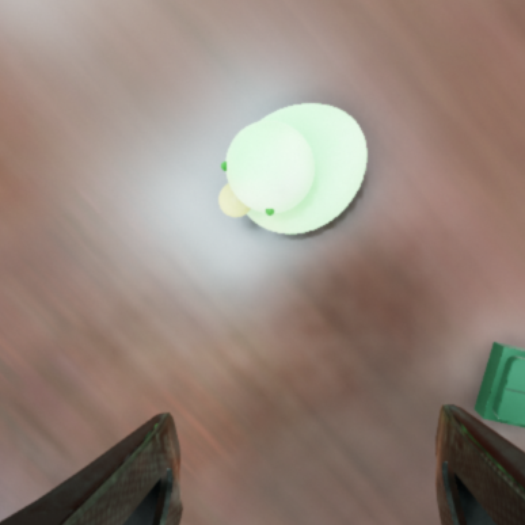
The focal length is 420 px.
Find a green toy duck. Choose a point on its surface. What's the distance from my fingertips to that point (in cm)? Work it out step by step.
Where the fingertips would meet: at (304, 434), depth ≈ 9.6 cm
Green toy duck: at (273, 170), depth ≈ 12.2 cm
Forward = object depth − fingertip depth = 12.2 − 9.6 = 2.6 cm
Right of the fingertips ≈ -0.9 cm
Down from the fingertips ≈ -6.9 cm
Distance = √(forward² + right² + down²) = √(2.6² + (-0.9)² + (-6.9)²) = 7.4 cm
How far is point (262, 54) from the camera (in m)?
0.162
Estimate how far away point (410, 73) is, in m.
0.163
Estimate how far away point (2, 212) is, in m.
0.170
